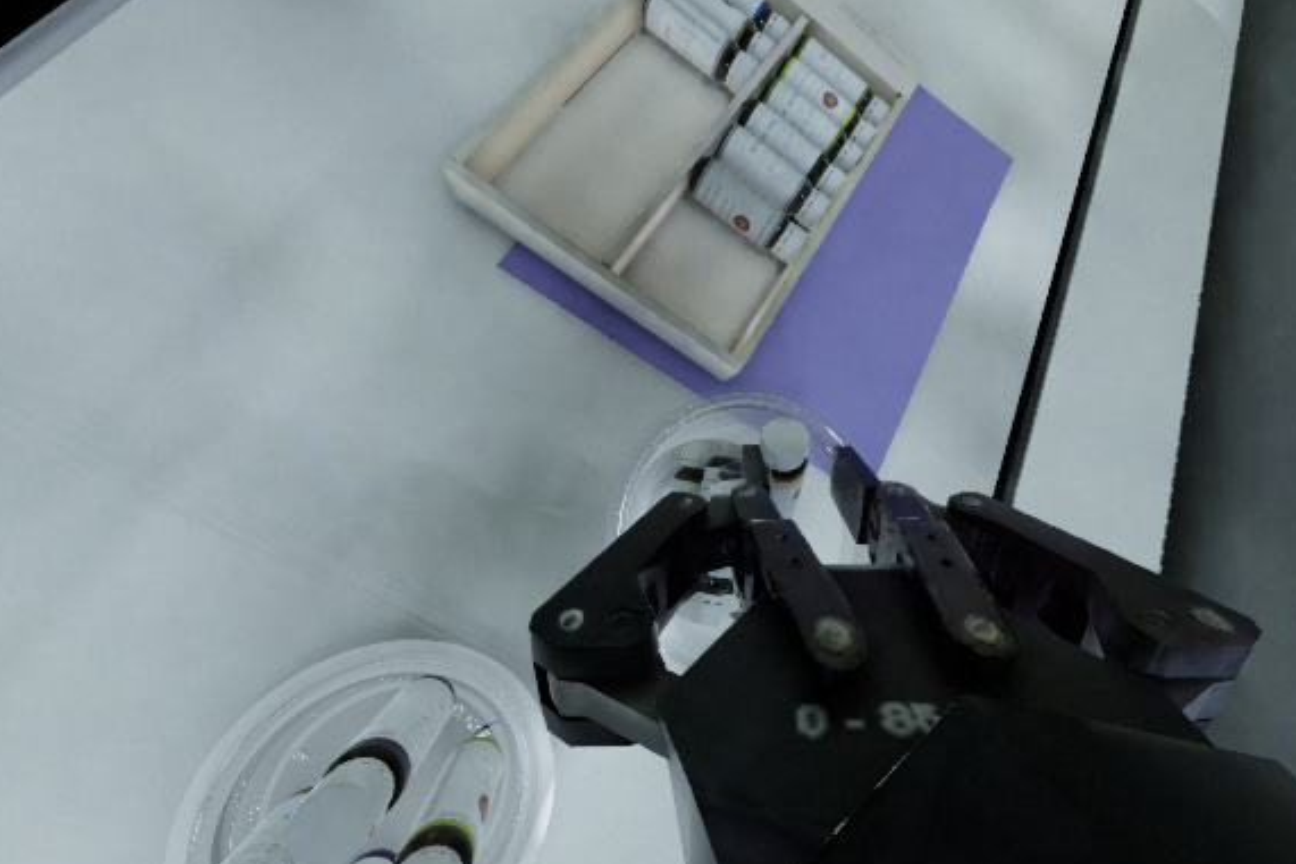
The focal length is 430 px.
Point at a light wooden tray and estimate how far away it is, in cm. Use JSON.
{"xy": [613, 134], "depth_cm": 26.7}
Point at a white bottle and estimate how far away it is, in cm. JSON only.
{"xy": [743, 37], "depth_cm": 28.0}
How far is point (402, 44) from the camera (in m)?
0.24
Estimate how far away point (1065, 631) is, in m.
0.10
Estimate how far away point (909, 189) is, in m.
0.33
